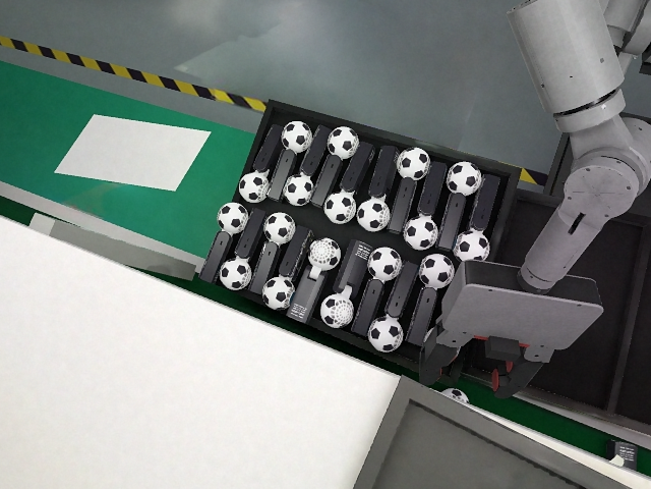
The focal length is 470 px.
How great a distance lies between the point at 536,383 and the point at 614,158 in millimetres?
666

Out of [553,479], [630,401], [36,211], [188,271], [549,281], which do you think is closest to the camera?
[553,479]

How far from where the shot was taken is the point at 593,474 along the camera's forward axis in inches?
19.32

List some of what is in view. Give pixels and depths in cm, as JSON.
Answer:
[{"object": "soccer ball gadget", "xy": [369, 220], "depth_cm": 92.1}]

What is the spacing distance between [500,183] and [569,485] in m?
0.582

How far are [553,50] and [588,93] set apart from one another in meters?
0.052

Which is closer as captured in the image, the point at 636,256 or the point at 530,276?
the point at 530,276

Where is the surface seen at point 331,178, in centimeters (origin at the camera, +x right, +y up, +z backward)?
(1.1, 13.5, -96.6)

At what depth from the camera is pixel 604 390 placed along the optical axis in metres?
0.974

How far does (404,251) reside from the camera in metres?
0.957

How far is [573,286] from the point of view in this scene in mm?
609

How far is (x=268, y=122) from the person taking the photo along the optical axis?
105.5 cm

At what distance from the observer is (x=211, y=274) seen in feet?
3.149

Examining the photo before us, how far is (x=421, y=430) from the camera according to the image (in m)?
0.543

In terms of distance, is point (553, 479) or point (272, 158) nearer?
point (553, 479)

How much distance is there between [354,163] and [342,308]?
0.294 meters

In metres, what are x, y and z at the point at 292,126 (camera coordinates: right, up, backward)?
(-0.070, 0.245, -0.982)

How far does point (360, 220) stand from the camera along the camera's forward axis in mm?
935
